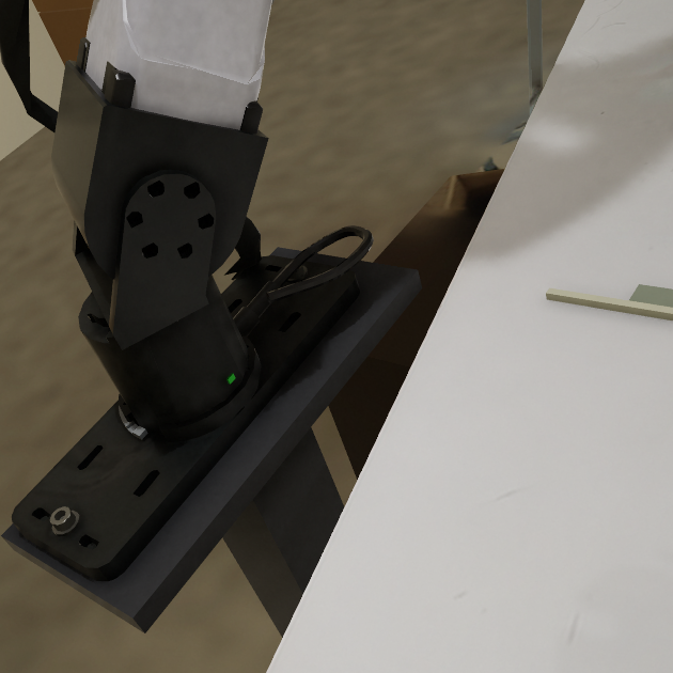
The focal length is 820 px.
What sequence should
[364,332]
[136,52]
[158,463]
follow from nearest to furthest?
1. [136,52]
2. [158,463]
3. [364,332]

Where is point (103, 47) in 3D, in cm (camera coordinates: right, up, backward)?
(-8.3, 10.2, -29.3)

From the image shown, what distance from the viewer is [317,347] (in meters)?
0.404

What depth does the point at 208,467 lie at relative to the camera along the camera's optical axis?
0.358 metres

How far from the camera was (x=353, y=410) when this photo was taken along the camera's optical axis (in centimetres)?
101.6

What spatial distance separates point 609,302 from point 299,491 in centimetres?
17.4

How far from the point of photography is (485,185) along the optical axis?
1.113 m

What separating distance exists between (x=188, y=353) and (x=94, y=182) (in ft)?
0.286

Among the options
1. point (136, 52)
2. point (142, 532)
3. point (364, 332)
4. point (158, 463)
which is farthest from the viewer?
point (364, 332)

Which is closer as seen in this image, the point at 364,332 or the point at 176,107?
the point at 176,107

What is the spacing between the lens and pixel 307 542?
43.8cm

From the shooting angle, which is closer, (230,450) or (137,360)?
(137,360)

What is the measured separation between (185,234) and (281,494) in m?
0.161

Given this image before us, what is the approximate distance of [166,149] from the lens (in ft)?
0.954

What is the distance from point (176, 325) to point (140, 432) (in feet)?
0.213

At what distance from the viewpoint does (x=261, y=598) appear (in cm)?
49.7

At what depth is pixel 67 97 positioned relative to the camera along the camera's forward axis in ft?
1.043

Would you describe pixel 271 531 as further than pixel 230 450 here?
Yes

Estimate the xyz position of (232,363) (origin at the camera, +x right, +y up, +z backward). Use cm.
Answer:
(-4.6, -1.2, -36.5)

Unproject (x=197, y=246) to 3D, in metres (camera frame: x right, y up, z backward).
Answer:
(-0.052, 0.034, -0.309)

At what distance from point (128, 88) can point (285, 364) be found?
0.507 ft

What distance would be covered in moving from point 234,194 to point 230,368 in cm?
8.5

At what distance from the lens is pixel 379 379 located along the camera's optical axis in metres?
0.937
